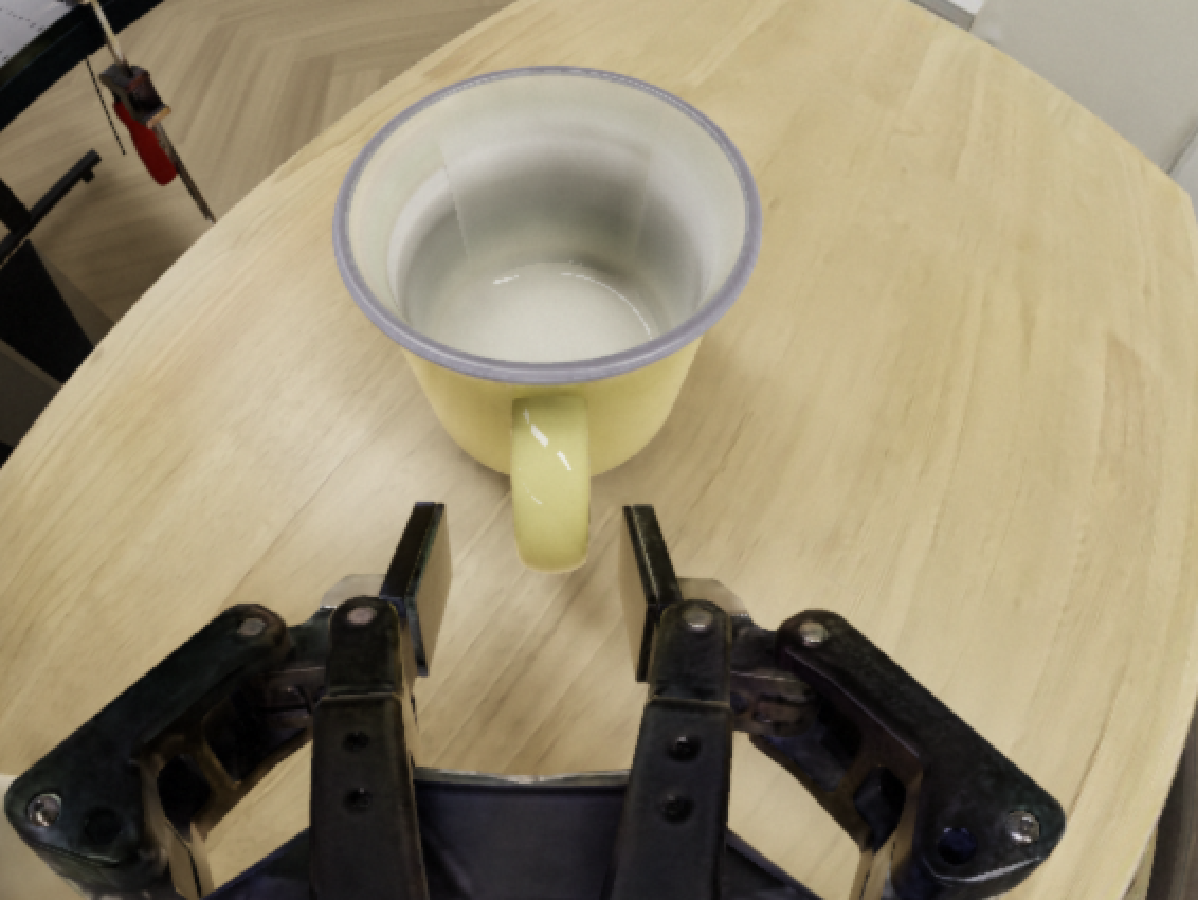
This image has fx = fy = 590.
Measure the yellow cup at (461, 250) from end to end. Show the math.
True size ≈ 9.2 cm
Opposite edges: (342, 181), (683, 379)
Size in the image = sqrt((683 - 342)^2 + (379 - 181)^2) = 394 px
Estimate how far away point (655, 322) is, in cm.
19.5
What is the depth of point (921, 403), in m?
0.190
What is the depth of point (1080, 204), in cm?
24.5
